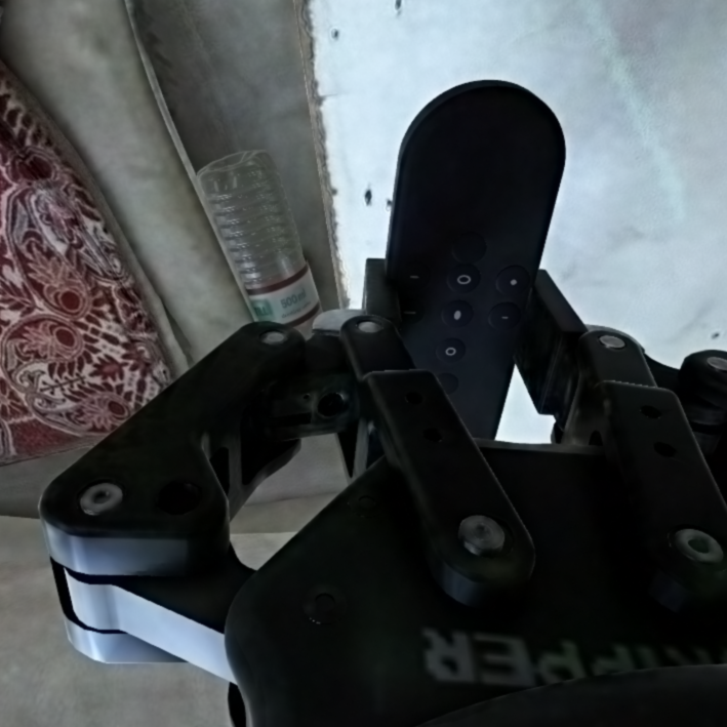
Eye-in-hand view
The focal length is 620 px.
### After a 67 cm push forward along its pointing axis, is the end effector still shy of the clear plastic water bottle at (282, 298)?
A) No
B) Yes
A) No

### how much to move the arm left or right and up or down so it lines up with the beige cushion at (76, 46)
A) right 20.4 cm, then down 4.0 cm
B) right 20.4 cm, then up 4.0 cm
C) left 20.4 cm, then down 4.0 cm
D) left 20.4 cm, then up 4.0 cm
D) left 20.4 cm, then up 4.0 cm

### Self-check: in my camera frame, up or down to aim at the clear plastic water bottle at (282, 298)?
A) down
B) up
A) down

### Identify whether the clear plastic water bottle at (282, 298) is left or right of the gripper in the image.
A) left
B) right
A) left

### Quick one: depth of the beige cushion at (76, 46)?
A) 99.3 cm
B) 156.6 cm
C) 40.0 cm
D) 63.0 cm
C) 40.0 cm

